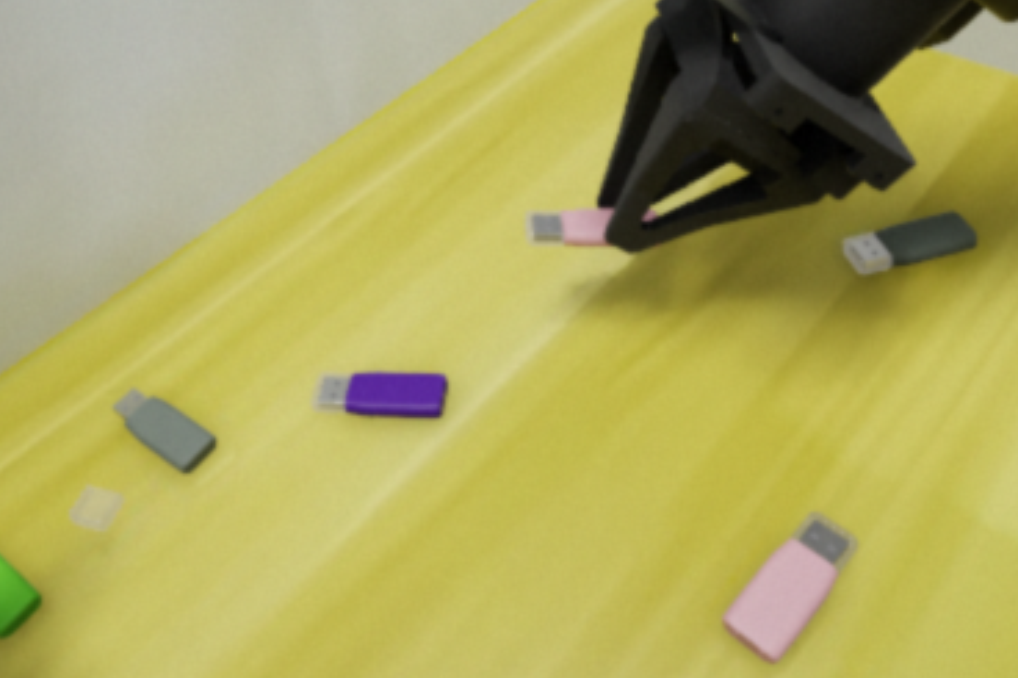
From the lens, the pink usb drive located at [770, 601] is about 30.6 centimetres away.
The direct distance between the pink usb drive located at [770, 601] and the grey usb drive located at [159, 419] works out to 24.2 centimetres.
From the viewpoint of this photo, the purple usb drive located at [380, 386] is 38.7 centimetres away.
